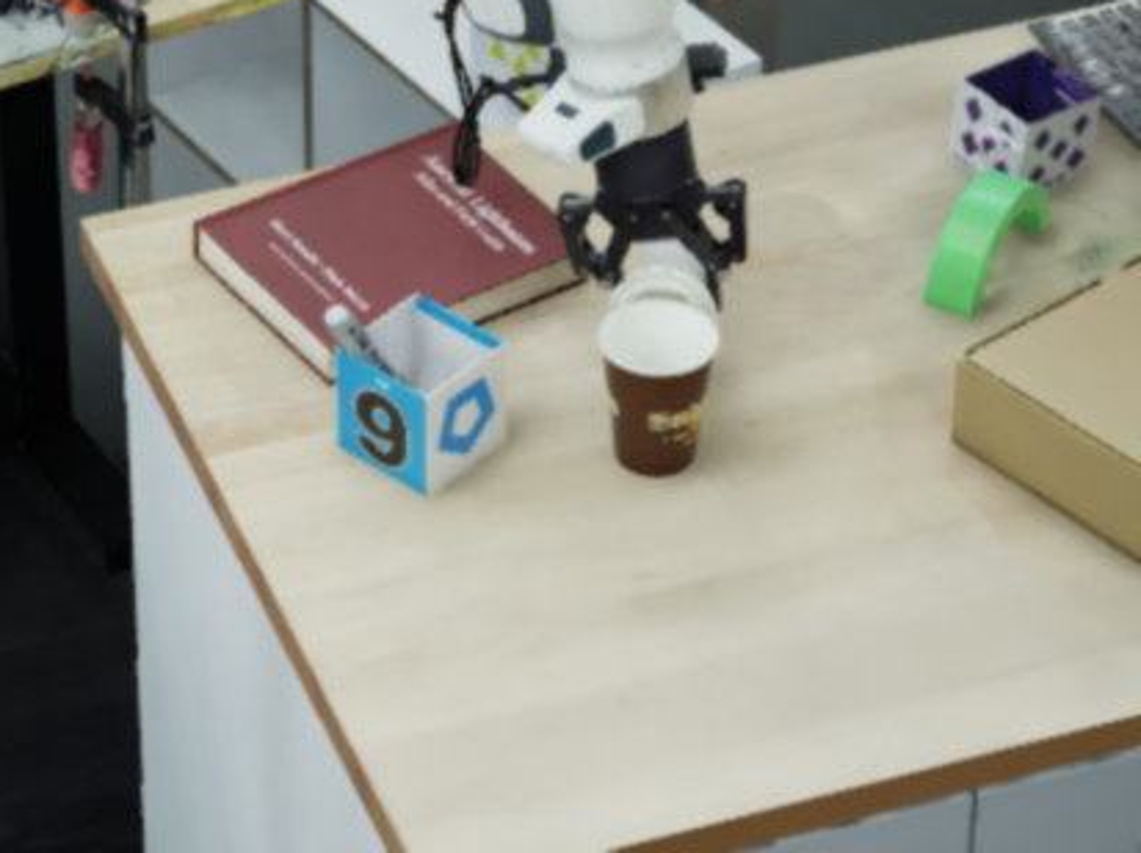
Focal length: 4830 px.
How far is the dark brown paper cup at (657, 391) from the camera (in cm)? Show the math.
True size: about 13.0 cm
Edges: (657, 300), (657, 476)
Apparent size = 476 - 300 = 176 px
Distance from the camera = focal length * true size / apparent size = 4830 * 13.0 / 176 = 356.8 cm
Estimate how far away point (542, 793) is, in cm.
329.5
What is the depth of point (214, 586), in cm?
377.4
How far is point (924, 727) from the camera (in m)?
3.340
